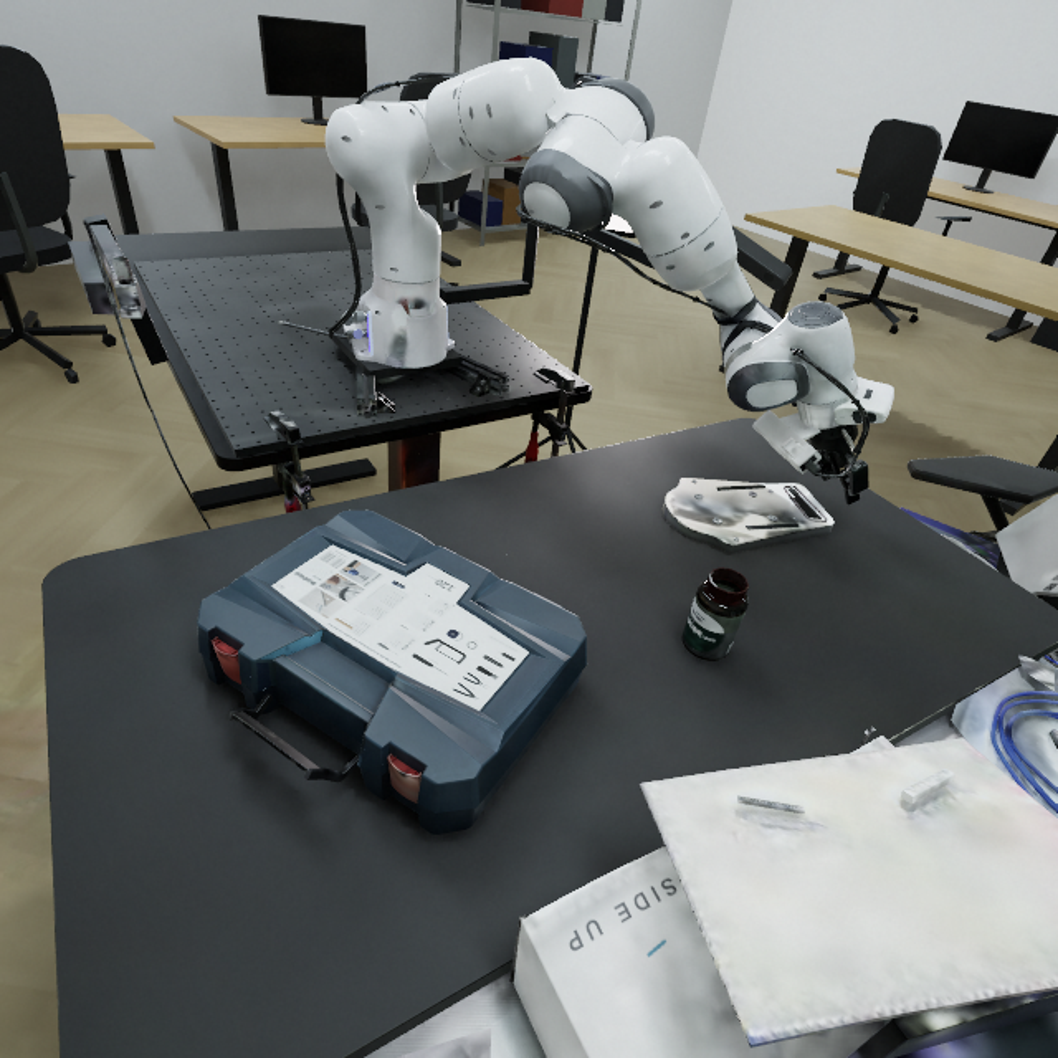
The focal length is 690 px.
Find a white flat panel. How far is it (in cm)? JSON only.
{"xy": [941, 857], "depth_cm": 49.8}
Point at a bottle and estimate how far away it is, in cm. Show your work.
Pixel: (711, 640)
Opposite edges: (700, 659), (732, 570)
Span in pixels = sqrt((732 - 700)^2 + (659 - 570)^2) = 95 px
True span ≈ 12.1 cm
Distance from the camera = focal length * true span / span in pixels = 690 * 12.1 / 95 = 87.9 cm
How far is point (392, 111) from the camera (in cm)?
97.0
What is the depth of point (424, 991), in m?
0.557
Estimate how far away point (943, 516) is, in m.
2.638
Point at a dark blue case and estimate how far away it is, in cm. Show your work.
Pixel: (367, 620)
Opposite edges: (224, 587), (533, 743)
Span in pixels = sqrt((533 - 224)^2 + (743 - 587)^2) = 346 px
True span ≈ 38.6 cm
Distance from the camera = focal length * true span / span in pixels = 690 * 38.6 / 346 = 77.0 cm
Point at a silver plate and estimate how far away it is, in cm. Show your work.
Pixel: (739, 503)
Opposite edges: (663, 512), (832, 523)
Span in pixels = sqrt((832 - 663)^2 + (523 - 512)^2) = 169 px
True span ≈ 28.3 cm
Distance from the camera = focal length * true span / span in pixels = 690 * 28.3 / 169 = 115.5 cm
